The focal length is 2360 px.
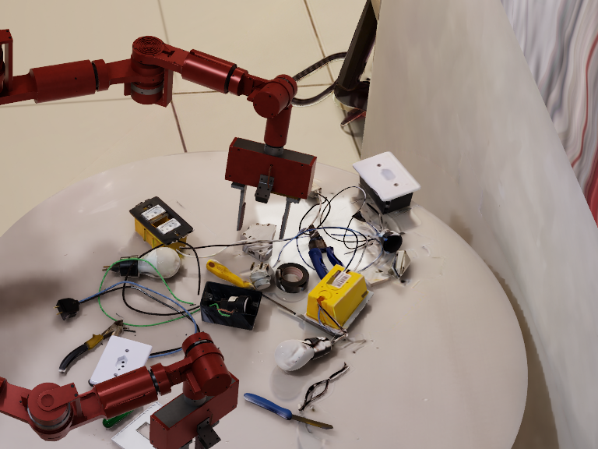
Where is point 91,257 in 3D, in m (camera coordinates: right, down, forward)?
(-0.395, 0.063, 4.486)

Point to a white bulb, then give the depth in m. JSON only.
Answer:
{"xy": [301, 351], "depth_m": 4.289}

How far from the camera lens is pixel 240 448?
4.179 m

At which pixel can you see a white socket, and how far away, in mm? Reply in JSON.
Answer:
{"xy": [381, 182], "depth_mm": 4620}

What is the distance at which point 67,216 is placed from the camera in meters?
4.560

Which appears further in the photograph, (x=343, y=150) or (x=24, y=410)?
(x=343, y=150)

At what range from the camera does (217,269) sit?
445.9 cm

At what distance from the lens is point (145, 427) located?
4197mm

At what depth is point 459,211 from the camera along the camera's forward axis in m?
4.903

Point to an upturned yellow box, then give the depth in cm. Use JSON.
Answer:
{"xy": [336, 306], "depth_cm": 435.9}

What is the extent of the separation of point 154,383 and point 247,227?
0.851 m

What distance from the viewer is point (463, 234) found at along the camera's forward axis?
16.046ft

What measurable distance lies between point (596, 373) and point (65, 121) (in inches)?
84.42

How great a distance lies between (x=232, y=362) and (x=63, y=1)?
84.25 inches

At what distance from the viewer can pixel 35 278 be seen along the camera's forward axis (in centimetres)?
443.6

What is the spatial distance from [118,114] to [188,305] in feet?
5.214

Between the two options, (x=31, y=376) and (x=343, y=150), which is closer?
(x=31, y=376)

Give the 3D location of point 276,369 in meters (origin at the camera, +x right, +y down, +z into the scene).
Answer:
(-0.042, 0.265, 4.320)

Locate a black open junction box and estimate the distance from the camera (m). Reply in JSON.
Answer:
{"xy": [222, 316], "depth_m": 4.361}

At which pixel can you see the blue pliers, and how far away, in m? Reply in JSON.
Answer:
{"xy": [315, 256], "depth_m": 4.504}

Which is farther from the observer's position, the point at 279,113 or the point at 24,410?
the point at 279,113

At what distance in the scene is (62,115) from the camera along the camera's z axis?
5910 mm
